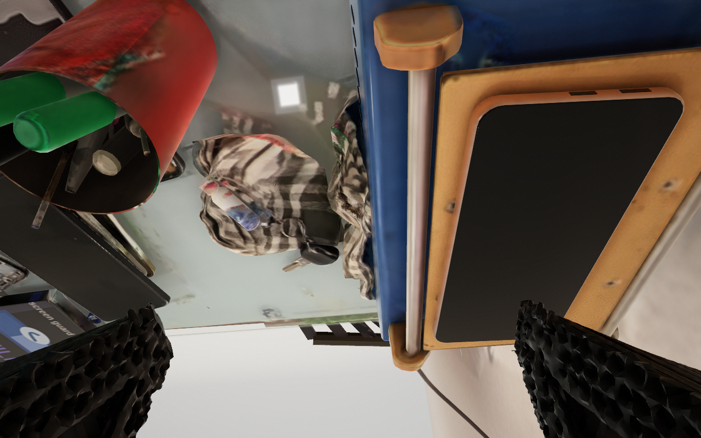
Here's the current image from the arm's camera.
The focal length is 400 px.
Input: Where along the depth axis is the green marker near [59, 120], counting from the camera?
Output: Approximately 0.122 m.
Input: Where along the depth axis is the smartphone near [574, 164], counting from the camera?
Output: Approximately 0.156 m.
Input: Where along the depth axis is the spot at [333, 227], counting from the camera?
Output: Approximately 0.319 m.
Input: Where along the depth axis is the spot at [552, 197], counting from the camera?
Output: Approximately 0.168 m.
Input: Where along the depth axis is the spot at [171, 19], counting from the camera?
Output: Approximately 0.199 m.
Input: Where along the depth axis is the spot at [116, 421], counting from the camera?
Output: Approximately 0.083 m.
